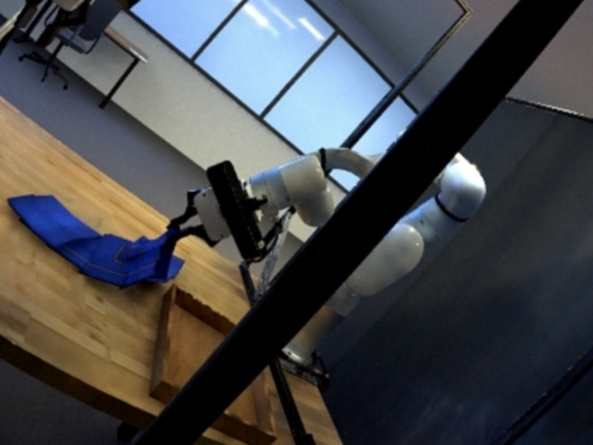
The surface at x=120, y=410 to the surface at x=111, y=337, how far?
Answer: 133 mm
Compared with the surface at x=120, y=410, is the denim trousers @ x=86, y=252 farther from the camera?
Answer: yep
Depth of the surface at x=304, y=259 from the viewer?
Answer: 342 mm
The surface at x=95, y=171 or the surface at x=200, y=347, which one's closer?
Answer: the surface at x=200, y=347
